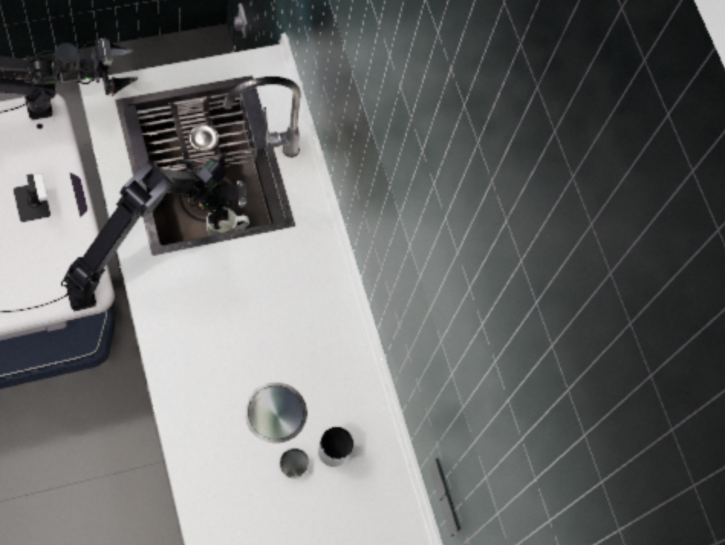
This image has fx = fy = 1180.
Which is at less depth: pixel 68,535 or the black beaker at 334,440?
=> black beaker at 334,440
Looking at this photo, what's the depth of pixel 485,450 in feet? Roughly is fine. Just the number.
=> 8
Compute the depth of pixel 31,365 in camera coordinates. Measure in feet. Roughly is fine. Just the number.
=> 12
